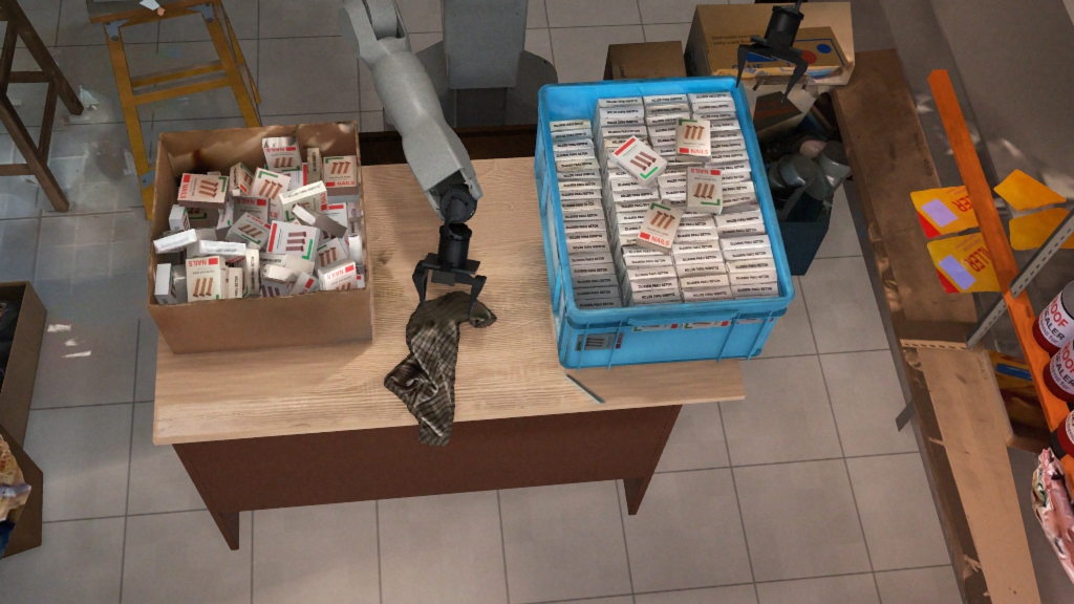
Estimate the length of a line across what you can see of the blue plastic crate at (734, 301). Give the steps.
True span: about 59.0 cm
Edge pixels: (653, 77), (673, 361)
Span in the image = sqrt((673 - 653)^2 + (361 - 77)^2) = 285 px
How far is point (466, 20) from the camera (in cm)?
251.8
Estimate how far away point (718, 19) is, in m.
3.069
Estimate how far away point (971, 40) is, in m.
2.916
